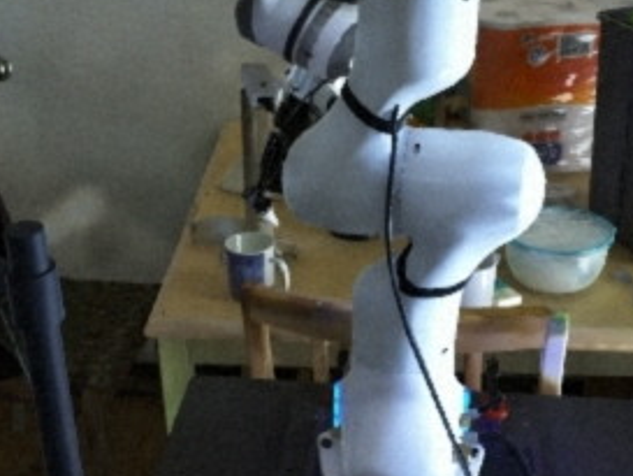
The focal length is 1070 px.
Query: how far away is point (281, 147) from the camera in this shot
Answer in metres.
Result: 1.57
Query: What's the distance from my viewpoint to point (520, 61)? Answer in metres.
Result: 2.00
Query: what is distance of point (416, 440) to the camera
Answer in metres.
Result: 1.13
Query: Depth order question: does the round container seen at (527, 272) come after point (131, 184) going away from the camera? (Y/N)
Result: N
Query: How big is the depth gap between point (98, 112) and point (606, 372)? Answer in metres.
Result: 0.79
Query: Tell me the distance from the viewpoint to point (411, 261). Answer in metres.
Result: 1.10
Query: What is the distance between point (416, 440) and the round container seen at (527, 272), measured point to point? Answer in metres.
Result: 0.61
